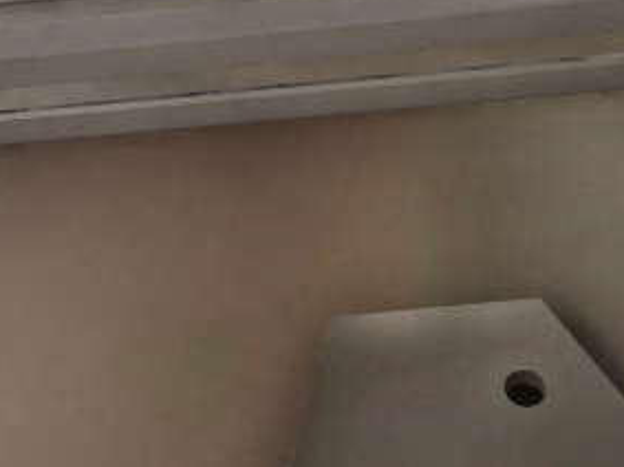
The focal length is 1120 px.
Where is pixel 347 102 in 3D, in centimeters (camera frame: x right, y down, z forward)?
(0.5, -2.0, 17.1)

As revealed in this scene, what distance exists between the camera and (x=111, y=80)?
17.5cm

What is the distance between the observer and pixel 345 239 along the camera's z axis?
0.162m

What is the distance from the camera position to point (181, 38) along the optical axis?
0.161 metres

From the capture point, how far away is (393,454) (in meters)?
0.136

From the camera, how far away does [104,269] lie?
0.164 m

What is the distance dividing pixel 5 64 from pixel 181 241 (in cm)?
3.7

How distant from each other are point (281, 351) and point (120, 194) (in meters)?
0.039

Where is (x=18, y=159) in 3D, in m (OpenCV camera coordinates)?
(-0.047, -0.012, 0.179)

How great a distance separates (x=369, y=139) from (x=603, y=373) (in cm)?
5.3

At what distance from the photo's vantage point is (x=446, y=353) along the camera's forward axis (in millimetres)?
143

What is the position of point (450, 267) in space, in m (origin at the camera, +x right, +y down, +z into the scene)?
(0.019, 0.005, 0.156)

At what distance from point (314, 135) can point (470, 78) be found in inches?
1.02

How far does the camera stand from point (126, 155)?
0.177m

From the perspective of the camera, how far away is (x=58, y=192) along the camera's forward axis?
0.174 m

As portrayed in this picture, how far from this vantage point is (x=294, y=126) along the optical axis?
0.175 meters

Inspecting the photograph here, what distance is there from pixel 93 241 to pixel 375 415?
54 mm
